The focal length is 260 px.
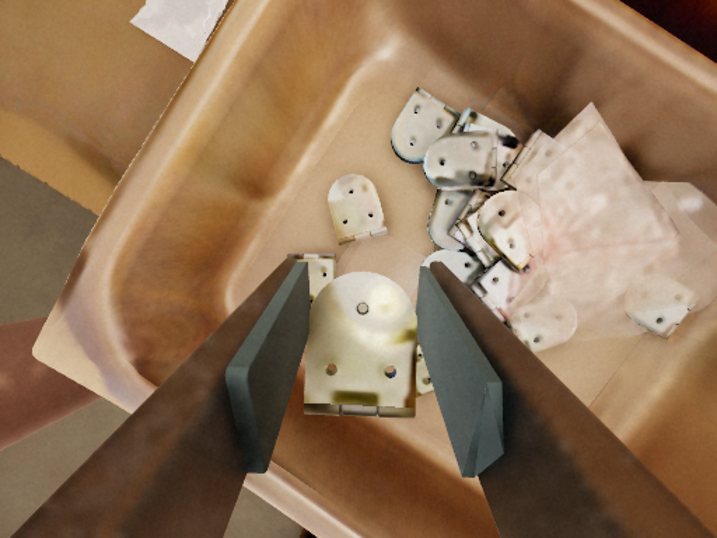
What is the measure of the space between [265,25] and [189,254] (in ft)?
0.374

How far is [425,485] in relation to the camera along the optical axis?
0.158 meters

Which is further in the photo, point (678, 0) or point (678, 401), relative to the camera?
point (678, 401)

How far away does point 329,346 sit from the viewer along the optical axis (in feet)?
0.252

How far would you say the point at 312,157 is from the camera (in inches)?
6.88

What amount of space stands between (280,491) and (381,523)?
0.050 meters

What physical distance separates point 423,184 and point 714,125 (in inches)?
4.94

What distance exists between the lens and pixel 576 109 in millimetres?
137

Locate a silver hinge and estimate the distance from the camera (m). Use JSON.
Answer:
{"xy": [455, 147], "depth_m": 0.156}

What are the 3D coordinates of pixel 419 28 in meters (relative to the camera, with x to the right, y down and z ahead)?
(0.033, -0.132, 0.143)

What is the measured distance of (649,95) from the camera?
116mm

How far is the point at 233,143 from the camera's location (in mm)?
127

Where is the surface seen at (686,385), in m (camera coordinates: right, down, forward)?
(0.192, 0.068, 0.152)

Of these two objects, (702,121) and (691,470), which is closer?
(702,121)

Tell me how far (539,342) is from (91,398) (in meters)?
0.672

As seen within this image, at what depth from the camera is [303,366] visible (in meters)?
0.181

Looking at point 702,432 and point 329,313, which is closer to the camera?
point 329,313

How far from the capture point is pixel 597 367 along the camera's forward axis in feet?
0.572
